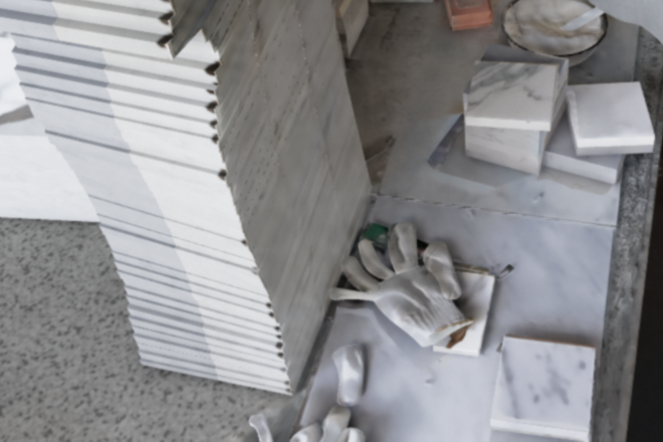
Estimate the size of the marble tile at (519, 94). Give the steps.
Real size ≈ 10.2 cm
Edges: (470, 91), (555, 97)
Size in the image = √((555 − 470)² + (97 − 91)²) = 85 px
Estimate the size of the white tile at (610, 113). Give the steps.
Real size ≈ 10.0 cm
Edges: (570, 116), (648, 112)
Size in the image = √((648 − 570)² + (116 − 112)²) = 78 px
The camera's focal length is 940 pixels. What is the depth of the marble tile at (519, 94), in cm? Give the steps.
Distance = focal length × real size ÷ size in the image = 940 × 10.2 ÷ 85 = 112.8 cm
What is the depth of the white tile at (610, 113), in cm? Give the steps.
Distance = focal length × real size ÷ size in the image = 940 × 10.0 ÷ 78 = 120.5 cm
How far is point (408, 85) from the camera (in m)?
1.33
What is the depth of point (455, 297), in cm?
106.1
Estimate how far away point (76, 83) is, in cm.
74.1
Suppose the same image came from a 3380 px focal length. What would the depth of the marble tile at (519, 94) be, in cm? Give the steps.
Distance = focal length × real size ÷ size in the image = 3380 × 10.2 ÷ 85 = 405.6 cm
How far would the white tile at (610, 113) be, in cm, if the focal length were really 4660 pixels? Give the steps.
Distance = focal length × real size ÷ size in the image = 4660 × 10.0 ÷ 78 = 597.4 cm
